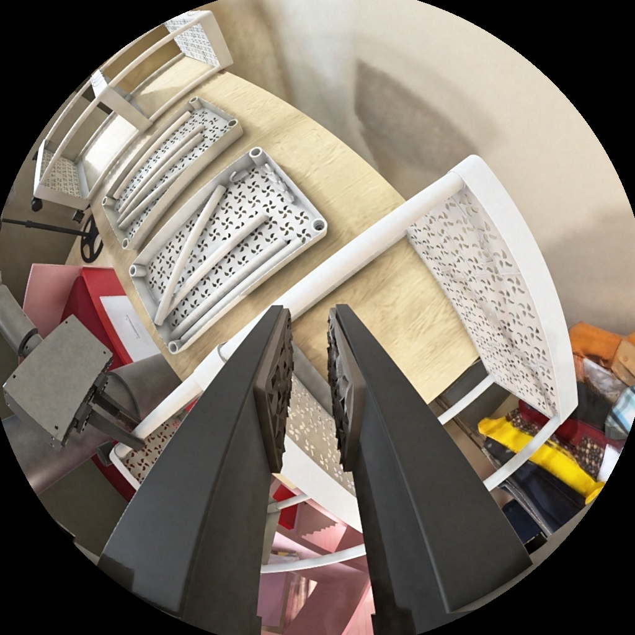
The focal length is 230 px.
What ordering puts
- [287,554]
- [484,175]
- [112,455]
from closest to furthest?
[484,175] < [112,455] < [287,554]

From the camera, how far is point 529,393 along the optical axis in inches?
8.44

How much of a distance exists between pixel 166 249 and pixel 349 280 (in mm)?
340

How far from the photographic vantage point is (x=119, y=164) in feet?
1.134

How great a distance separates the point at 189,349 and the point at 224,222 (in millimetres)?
234

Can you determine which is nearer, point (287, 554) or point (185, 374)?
point (185, 374)

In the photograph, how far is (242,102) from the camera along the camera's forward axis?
1.047 feet

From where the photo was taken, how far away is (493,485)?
0.162 meters

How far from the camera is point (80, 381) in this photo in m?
0.150

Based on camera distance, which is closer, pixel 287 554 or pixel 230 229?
pixel 230 229

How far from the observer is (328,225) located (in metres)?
0.339

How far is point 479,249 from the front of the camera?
0.183 metres

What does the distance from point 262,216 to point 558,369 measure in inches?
17.24

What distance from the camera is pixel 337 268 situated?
0.152 metres

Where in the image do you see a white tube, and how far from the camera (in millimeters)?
(219,293), 338 millimeters

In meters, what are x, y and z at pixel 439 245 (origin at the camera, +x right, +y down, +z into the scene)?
(0.155, -0.092, 0.253)

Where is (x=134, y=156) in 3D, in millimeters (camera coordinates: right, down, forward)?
(-414, -365, 308)

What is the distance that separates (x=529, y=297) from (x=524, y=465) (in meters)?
0.455

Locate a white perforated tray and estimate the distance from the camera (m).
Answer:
(145, 259), 0.346 m
